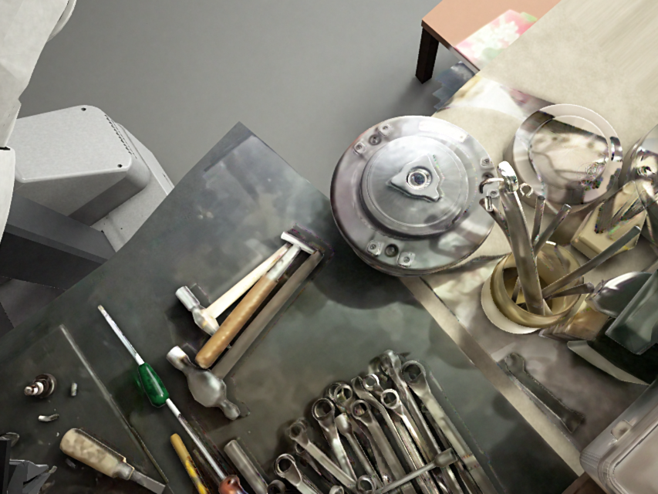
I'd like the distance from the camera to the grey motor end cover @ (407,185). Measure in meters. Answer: 0.610 m
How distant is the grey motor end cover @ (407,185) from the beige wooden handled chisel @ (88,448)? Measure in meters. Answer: 0.510 m
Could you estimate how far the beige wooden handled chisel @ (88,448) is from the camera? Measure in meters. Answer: 0.659 m
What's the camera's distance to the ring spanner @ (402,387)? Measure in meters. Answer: 0.650 m
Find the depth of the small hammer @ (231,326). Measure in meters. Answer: 0.669 m
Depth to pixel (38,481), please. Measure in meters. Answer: 0.573 m
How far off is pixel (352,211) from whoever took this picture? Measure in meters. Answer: 0.641 m
